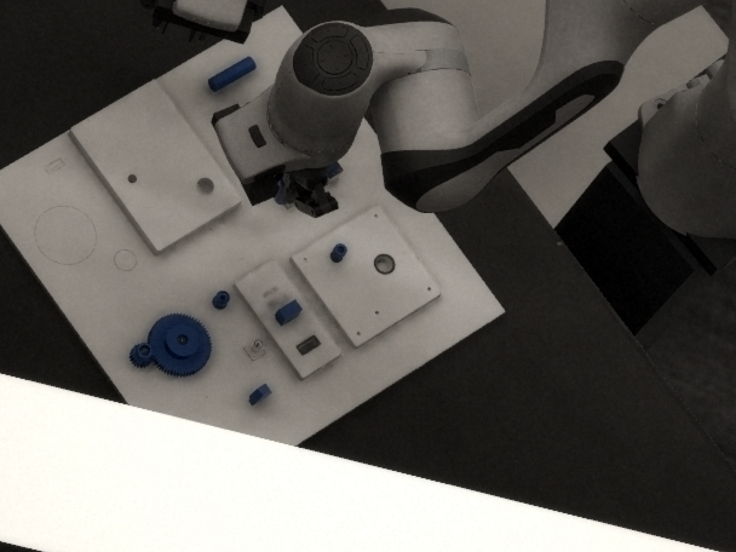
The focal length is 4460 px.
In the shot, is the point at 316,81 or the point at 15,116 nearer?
the point at 316,81

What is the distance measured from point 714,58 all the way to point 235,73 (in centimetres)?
94.8

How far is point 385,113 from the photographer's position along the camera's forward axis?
403.0 centimetres

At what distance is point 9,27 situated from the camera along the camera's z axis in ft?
14.43

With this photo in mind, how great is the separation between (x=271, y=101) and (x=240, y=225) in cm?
31.5

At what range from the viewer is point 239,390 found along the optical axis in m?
4.32

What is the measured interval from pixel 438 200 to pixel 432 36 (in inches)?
5.86

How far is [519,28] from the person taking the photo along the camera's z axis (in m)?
5.15

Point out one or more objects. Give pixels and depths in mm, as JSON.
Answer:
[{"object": "large blue gear", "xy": [174, 323], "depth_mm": 4312}]

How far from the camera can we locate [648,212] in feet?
14.81

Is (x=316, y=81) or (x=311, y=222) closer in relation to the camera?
(x=316, y=81)

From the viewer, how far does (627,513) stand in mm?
4384

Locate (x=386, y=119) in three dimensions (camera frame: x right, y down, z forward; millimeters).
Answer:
(17, -142, 4029)

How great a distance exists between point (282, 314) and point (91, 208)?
21.3 centimetres

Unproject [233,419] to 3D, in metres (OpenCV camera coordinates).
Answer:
(-0.130, 0.138, 4.303)

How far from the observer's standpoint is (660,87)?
16.957ft

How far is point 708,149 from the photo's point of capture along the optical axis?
4.38m
